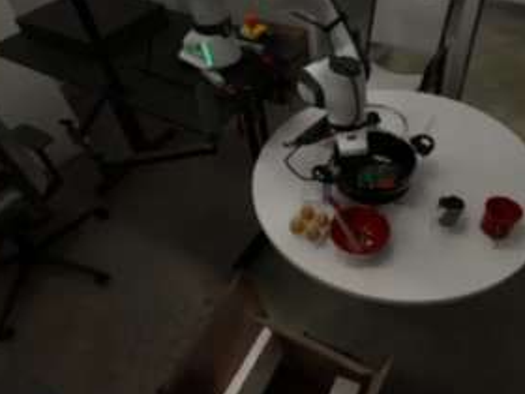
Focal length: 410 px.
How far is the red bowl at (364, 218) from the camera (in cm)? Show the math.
True size ≈ 15.9 cm
Edge pixels: (330, 231), (389, 231)
Size in the image = 389 - 330 = 59 px
Depth = focal length × true size / size in the image = 410 × 15.9 / 59 = 110.5 cm
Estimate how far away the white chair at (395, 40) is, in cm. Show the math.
True size ≈ 47.3 cm
Edge pixels: (367, 36), (448, 48)
Size in the image = √((448 - 367)² + (48 - 36)²) = 82 px
Depth = focal length × true size / size in the image = 410 × 47.3 / 82 = 236.5 cm
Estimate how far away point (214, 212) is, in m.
2.15
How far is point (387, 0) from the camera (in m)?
2.24
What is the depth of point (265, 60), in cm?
142.9
